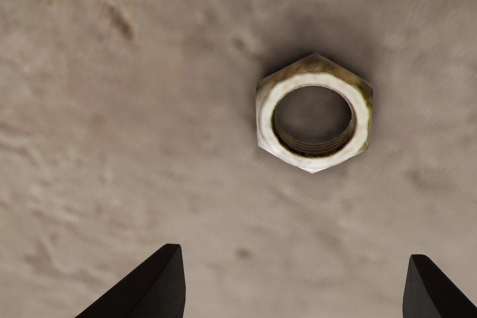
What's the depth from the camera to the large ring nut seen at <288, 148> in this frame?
19 centimetres
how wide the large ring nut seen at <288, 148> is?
3 centimetres
